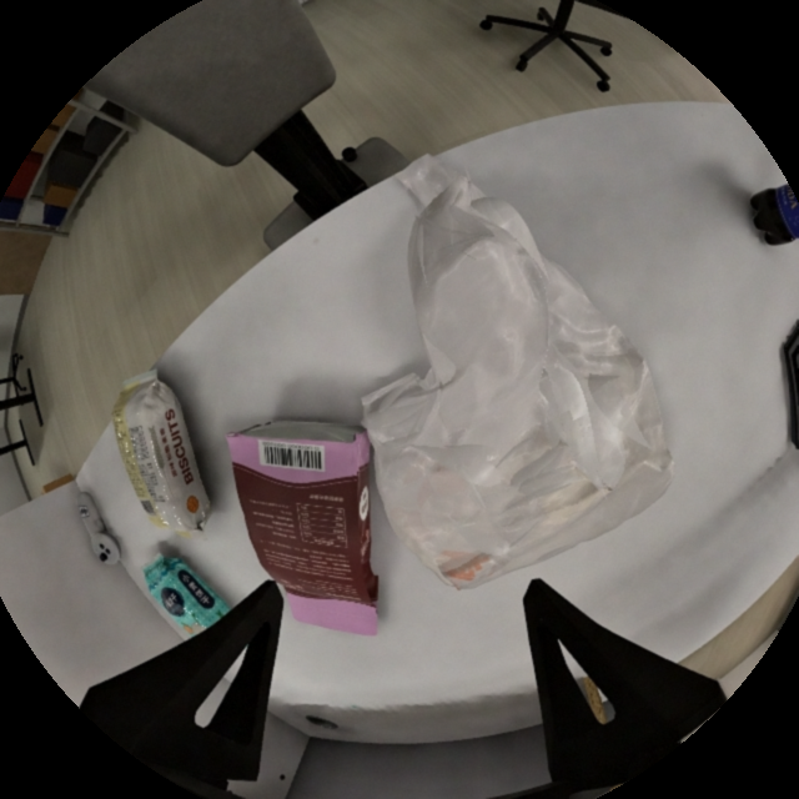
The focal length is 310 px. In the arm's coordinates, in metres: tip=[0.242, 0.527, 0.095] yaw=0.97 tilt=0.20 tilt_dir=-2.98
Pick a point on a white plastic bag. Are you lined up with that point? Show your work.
White plastic bag: pixel (498, 467)
Where the gripper would land: (423, 482)
Error right in the image ≈ 0.045 m
Error up in the image ≈ 0.012 m
Image right, in the arm's axes = (cos(yaw), sin(yaw)) = (cos(0.97), sin(0.97)) = (0.565, 0.825)
Image up, in the arm's axes = (-sin(yaw), cos(yaw)) = (-0.825, 0.565)
Move = error right * image right + error up * image up = 0.045 * (0.565, 0.825) + 0.012 * (-0.825, 0.565) = (0.016, 0.044) m
New position = tip + move = (0.242, 0.527) + (0.016, 0.044) = (0.258, 0.571) m
Length of the move = sqrt(0.016^2 + 0.044^2) = 0.047 m
Lined up (within 0.02 m)? 0.047 >= 0.02, so no
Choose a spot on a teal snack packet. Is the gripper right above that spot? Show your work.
Teal snack packet: pixel (196, 617)
Where the gripper would land: (423, 482)
Error right in the image ≈ -0.247 m
Error up in the image ≈ -0.208 m
Image right, in the arm's axes = (cos(yaw), sin(yaw)) = (cos(0.97), sin(0.97)) = (0.565, 0.825)
Image up, in the arm's axes = (-sin(yaw), cos(yaw)) = (-0.825, 0.565)
Move = error right * image right + error up * image up = -0.247 * (0.565, 0.825) + (-0.208) * (-0.825, 0.565) = (0.032, -0.321) m
New position = tip + move = (0.242, 0.527) + (0.032, -0.321) = (0.274, 0.206) m
Length of the move = sqrt(0.032^2 + (-0.321)^2) = 0.323 m
Lined up (within 0.02 m)? 0.323 >= 0.02, so no
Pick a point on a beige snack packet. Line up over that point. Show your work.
Beige snack packet: pixel (161, 447)
Where the gripper would land: (423, 482)
Error right in the image ≈ -0.215 m
Error up in the image ≈ 0.006 m
Image right, in the arm's axes = (cos(yaw), sin(yaw)) = (cos(0.97), sin(0.97)) = (0.565, 0.825)
Image up, in the arm's axes = (-sin(yaw), cos(yaw)) = (-0.825, 0.565)
Move = error right * image right + error up * image up = -0.215 * (0.565, 0.825) + 0.006 * (-0.825, 0.565) = (-0.126, -0.174) m
New position = tip + move = (0.242, 0.527) + (-0.126, -0.174) = (0.116, 0.353) m
Length of the move = sqrt((-0.126)^2 + (-0.174)^2) = 0.215 m
Lined up to begin with (within 0.02 m)? 0.215 >= 0.02, so no
